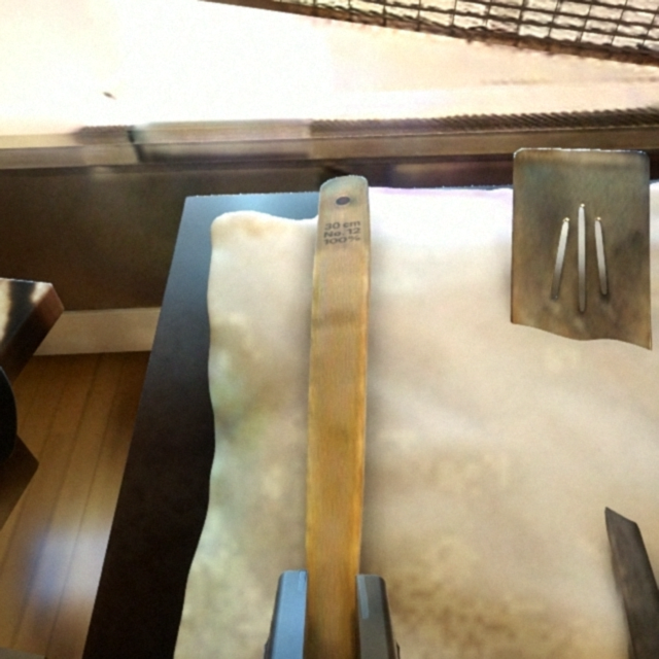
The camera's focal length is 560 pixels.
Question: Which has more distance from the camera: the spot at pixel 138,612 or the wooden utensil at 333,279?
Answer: the wooden utensil at 333,279

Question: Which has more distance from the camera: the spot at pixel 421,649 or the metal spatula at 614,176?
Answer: the metal spatula at 614,176

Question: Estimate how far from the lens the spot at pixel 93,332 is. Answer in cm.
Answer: about 120.0 cm

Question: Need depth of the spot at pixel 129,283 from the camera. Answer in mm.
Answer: about 1123 mm

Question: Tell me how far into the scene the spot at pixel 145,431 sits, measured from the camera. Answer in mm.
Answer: about 223 mm

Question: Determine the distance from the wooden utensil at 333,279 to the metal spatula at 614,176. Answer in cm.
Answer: about 12.1 cm

